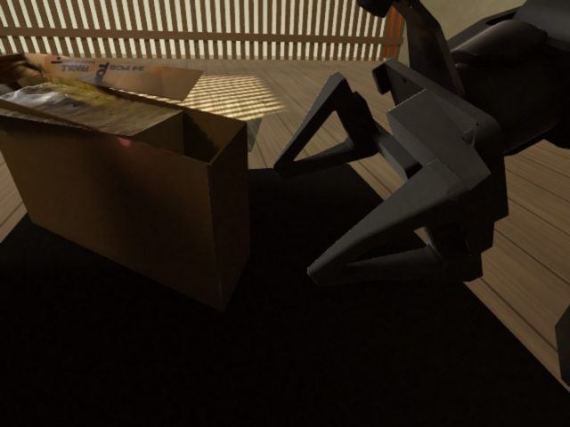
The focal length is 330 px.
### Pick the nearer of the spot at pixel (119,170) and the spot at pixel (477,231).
the spot at pixel (477,231)

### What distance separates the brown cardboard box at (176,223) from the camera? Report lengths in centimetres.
42.5 centimetres

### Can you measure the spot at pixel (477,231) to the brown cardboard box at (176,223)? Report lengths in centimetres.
36.4 centimetres

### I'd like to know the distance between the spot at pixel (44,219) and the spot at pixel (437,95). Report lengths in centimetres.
69.8 centimetres

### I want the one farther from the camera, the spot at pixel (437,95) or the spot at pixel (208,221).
the spot at pixel (208,221)

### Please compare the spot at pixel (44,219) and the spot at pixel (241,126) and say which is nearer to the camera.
the spot at pixel (241,126)

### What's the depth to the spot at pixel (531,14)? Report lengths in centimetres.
17.5 centimetres

